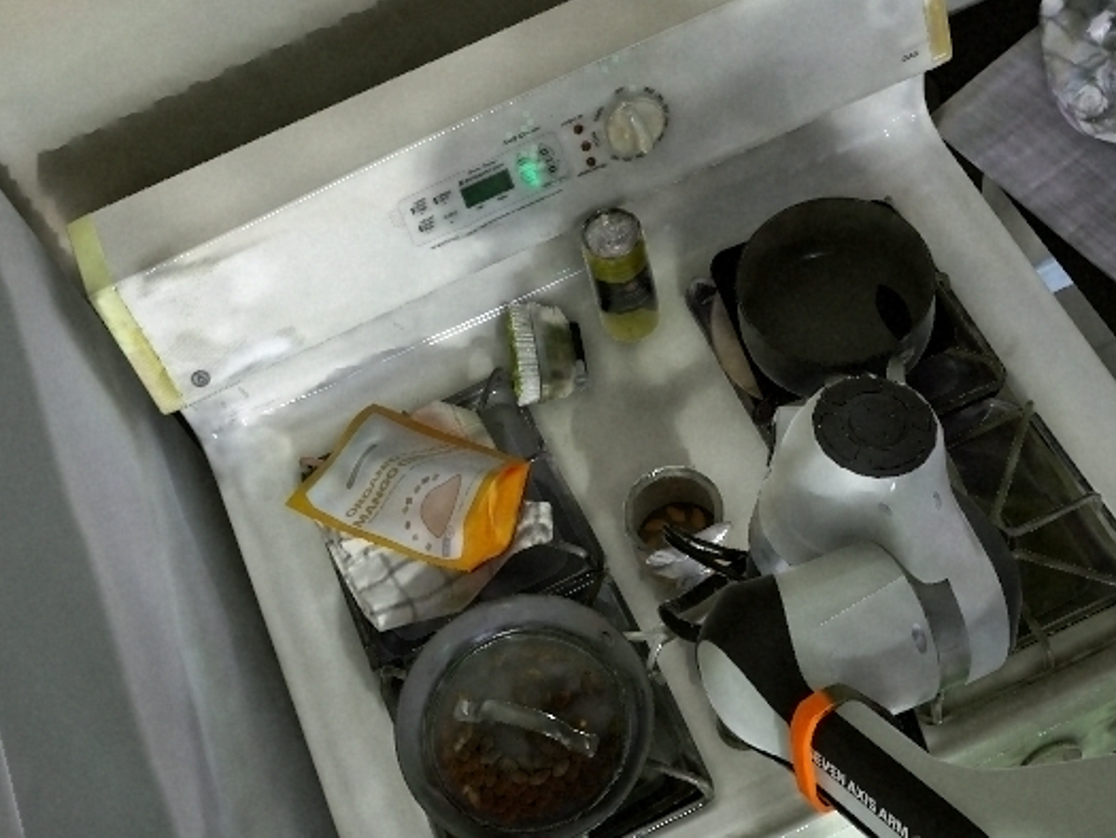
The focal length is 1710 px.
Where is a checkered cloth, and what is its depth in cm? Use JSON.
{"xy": [1106, 28], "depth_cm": 177.5}
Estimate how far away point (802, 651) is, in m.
0.90
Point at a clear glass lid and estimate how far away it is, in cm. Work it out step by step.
Pixel: (528, 707)
Edge pixels: (453, 805), (601, 657)
Size in the image = √((601 - 453)² + (805 - 657)²) = 209 px
True size ≈ 16.5 cm
Distance from the camera = focal length × true size / size in the image = 1710 × 16.5 / 209 = 135.0 cm
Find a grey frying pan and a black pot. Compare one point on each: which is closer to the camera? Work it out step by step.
Grey frying pan: at (415, 766), depth ≈ 134.8 cm
Black pot: at (787, 290), depth ≈ 151.6 cm
Compare the depths: 134.8 < 151.6
Closer to the camera: grey frying pan
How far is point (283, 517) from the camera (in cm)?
155.4
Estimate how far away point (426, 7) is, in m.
1.58
